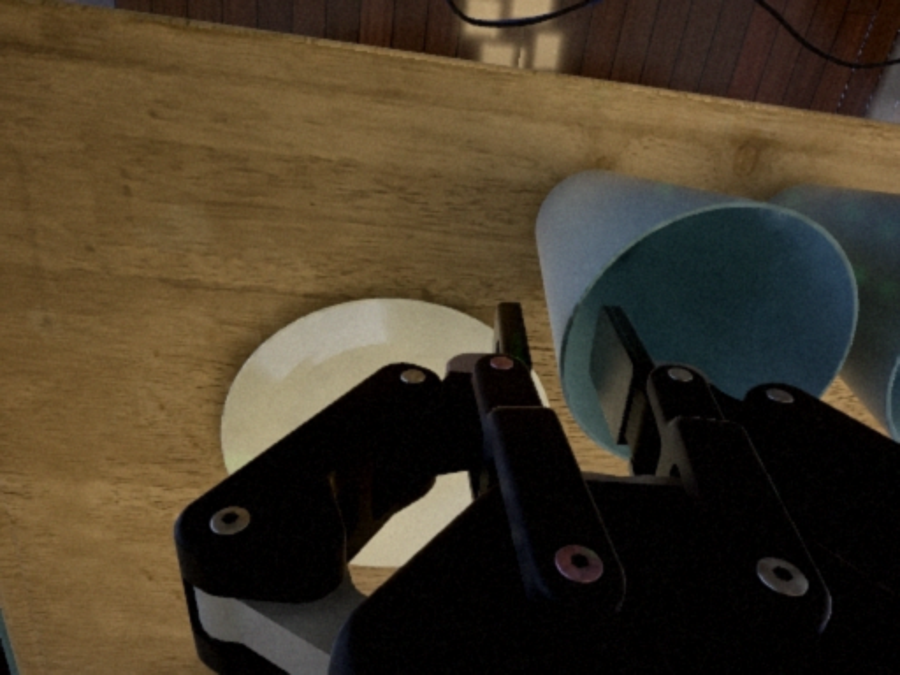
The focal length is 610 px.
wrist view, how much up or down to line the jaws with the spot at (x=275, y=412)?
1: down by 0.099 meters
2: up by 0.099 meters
1
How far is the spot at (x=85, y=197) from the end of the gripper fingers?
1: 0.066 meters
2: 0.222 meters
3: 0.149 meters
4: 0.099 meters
2
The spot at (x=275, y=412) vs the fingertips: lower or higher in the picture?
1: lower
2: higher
1
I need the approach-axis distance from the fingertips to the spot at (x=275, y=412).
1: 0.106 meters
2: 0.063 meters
1
